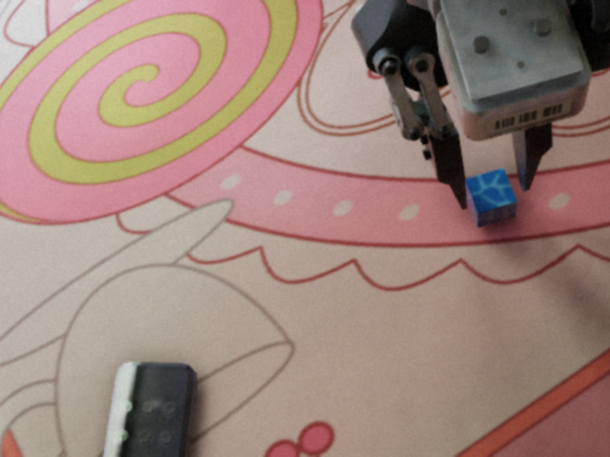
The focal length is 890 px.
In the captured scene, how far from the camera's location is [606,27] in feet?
0.935

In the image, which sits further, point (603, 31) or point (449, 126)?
point (449, 126)

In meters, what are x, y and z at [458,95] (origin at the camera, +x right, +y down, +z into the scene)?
(0.050, -0.043, 0.290)

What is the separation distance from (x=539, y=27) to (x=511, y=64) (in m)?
0.014

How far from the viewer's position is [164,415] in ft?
1.402

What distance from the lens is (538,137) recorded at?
1.313 feet

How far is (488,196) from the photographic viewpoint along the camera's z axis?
435 millimetres

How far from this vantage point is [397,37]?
1.118 ft

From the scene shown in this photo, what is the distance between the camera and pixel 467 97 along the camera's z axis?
0.288 meters

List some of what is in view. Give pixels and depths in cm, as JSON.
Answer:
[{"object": "bright blue marbled block", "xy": [498, 203], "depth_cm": 43.2}]

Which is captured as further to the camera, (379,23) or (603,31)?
(379,23)

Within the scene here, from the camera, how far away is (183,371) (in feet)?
1.426

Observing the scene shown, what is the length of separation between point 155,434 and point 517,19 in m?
0.256

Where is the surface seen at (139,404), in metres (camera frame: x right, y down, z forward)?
(-0.081, 0.085, 0.432)

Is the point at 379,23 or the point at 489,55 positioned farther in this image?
the point at 379,23

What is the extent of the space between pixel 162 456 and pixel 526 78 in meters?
0.249

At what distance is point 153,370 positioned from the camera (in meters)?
0.438
